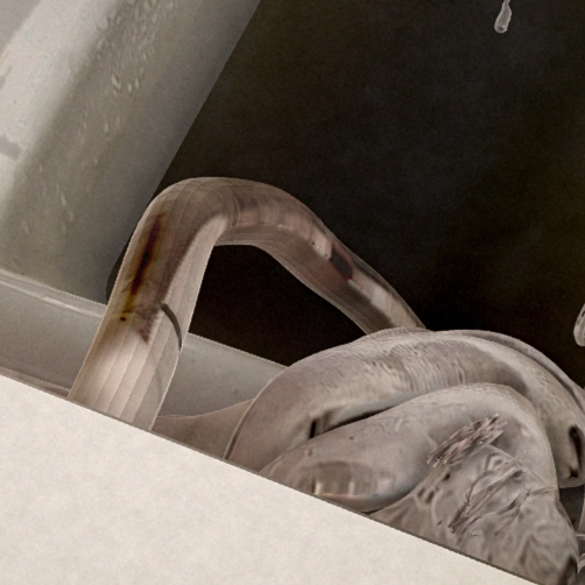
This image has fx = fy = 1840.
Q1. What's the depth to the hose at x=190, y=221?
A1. Approx. 41.4 cm

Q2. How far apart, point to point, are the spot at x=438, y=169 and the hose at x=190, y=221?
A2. Approx. 48.4 cm

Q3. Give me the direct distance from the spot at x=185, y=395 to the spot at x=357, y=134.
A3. Approx. 28.5 cm

